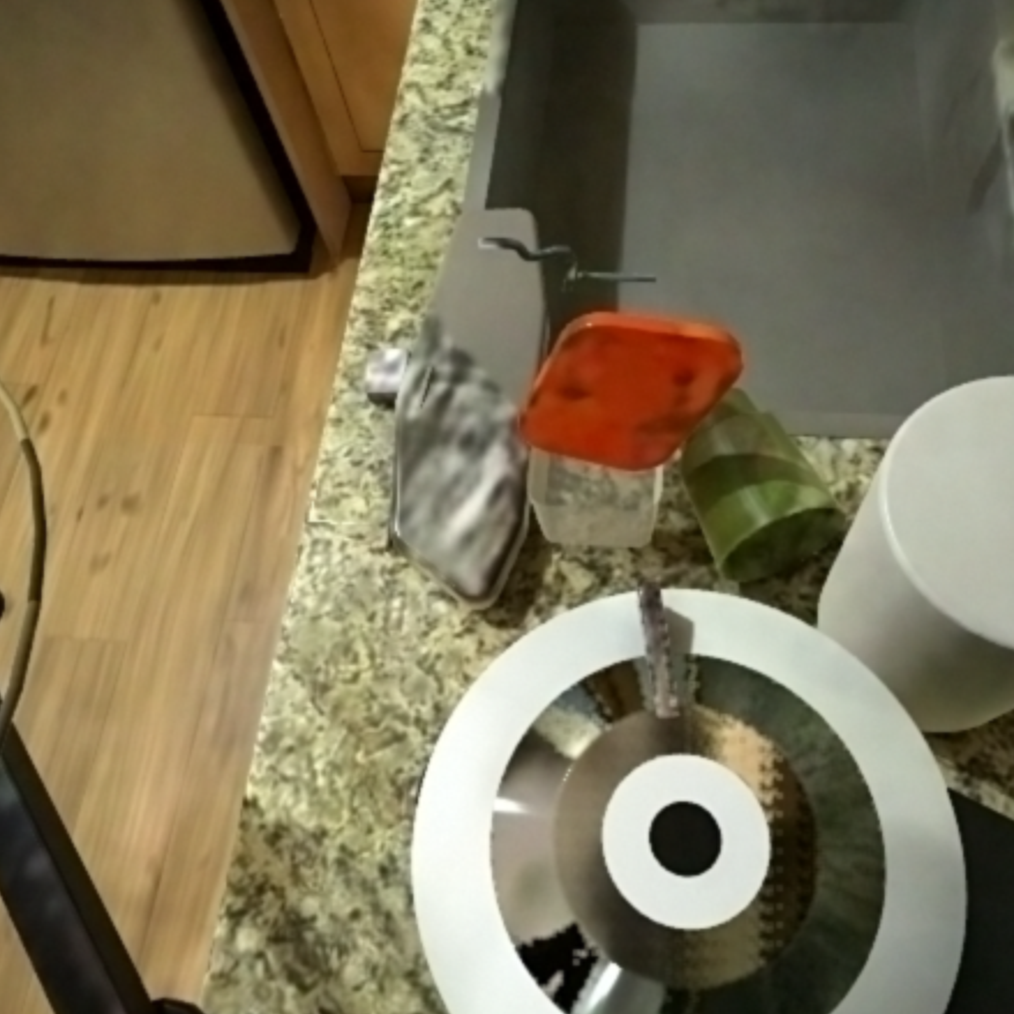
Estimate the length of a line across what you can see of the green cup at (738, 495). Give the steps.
True size: about 7.2 cm
Edge pixels: (700, 524), (800, 450)
Apparent size = sqrt((800 - 700)^2 + (524 - 450)^2) = 124 px
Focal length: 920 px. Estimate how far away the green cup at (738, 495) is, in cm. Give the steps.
Distance = focal length * true size / apparent size = 920 * 7.2 / 124 = 53.4 cm
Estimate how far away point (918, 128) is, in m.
0.934
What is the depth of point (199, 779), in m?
1.409
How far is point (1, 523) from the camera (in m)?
1.625
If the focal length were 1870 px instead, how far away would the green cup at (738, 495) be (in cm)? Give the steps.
Distance = focal length * true size / apparent size = 1870 * 7.2 / 124 = 108.6 cm
